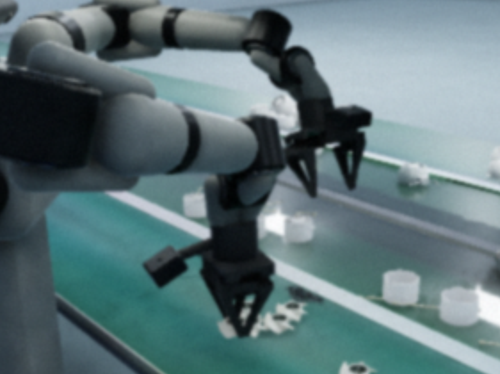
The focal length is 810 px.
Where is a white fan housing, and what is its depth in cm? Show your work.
Location: (459, 312)
Edges: (437, 307), (478, 307)
Apparent size = 478 - 437 = 41 px
Physical size ≈ 5.4 cm
Depth = focal length × physical size / apparent size = 810 × 5.4 / 41 = 106.7 cm
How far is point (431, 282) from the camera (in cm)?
122.5
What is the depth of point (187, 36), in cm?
124.9
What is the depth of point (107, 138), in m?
0.64
